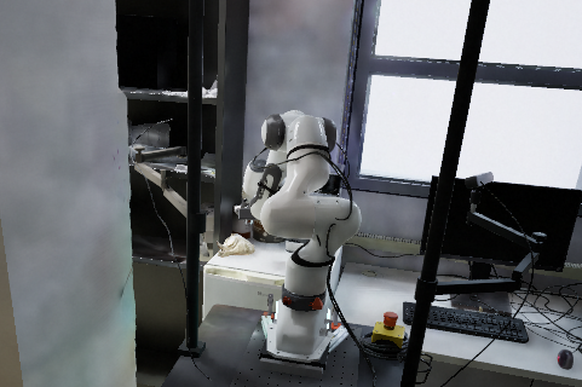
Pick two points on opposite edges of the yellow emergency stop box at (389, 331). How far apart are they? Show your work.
True span ≈ 9.0 cm
Opposite edges: (385, 344), (395, 313)
Apparent span = √((395 − 385)² + (344 − 313)²) = 33 px
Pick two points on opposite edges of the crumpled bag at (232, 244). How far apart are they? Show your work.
True span ≈ 13.7 cm
Opposite edges: (217, 246), (250, 243)
Apparent span = √((250 − 217)² + (246 − 243)²) = 33 px
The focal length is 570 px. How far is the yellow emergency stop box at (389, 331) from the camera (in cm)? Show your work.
Distance = focal length × true span / apparent span = 570 × 9.0 / 33 = 155.5 cm
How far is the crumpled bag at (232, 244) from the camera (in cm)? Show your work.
Distance = focal length × true span / apparent span = 570 × 13.7 / 33 = 236.6 cm
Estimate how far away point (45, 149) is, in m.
1.07
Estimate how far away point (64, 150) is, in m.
1.13
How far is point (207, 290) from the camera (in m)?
2.25
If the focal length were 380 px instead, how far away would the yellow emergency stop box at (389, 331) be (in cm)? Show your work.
Distance = focal length × true span / apparent span = 380 × 9.0 / 33 = 103.6 cm
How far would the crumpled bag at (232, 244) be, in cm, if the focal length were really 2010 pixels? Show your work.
Distance = focal length × true span / apparent span = 2010 × 13.7 / 33 = 834.5 cm
